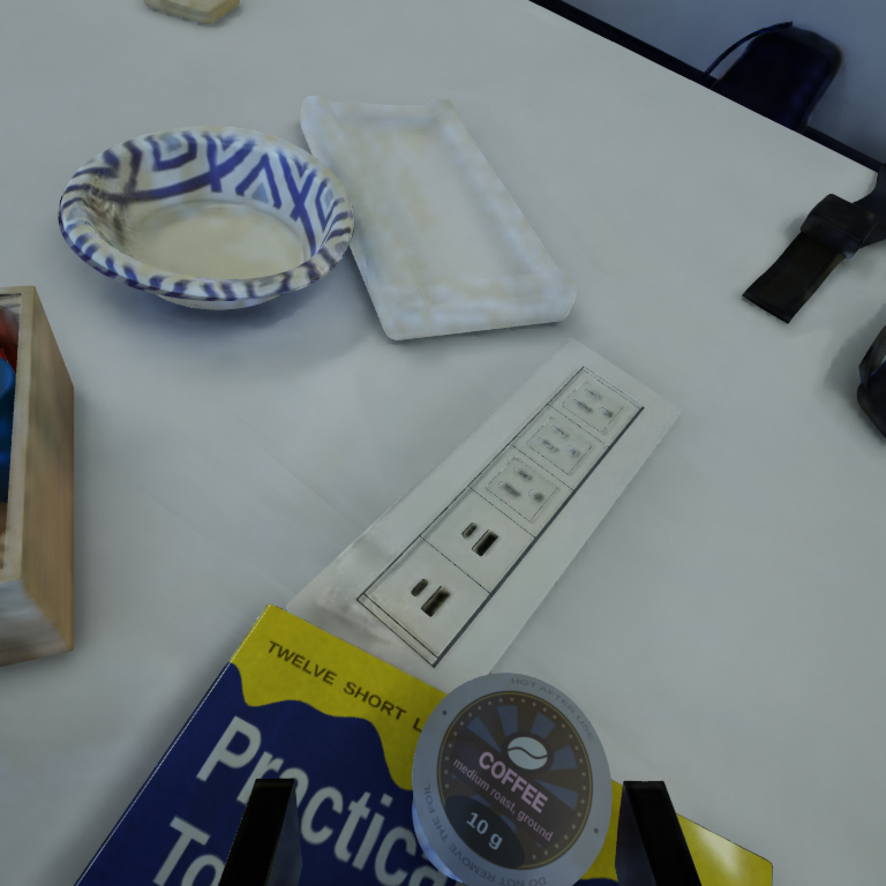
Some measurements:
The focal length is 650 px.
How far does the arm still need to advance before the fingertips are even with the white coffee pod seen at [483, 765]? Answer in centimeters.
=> 2.9
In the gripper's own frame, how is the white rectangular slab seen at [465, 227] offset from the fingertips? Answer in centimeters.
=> right: 1.2 / up: 10.6 / forward: 34.0
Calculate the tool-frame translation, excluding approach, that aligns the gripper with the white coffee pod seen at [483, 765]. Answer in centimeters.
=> right: 0.7 / down: 2.2
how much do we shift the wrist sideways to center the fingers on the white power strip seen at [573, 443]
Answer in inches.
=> right: 2.6
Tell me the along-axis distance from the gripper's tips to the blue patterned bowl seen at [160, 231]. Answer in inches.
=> 12.0
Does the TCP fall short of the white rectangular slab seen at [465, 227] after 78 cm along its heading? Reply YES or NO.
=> NO
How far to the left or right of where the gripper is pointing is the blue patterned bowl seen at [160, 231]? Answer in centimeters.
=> left: 17.0
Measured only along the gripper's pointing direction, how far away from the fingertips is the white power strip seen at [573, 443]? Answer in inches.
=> 9.1
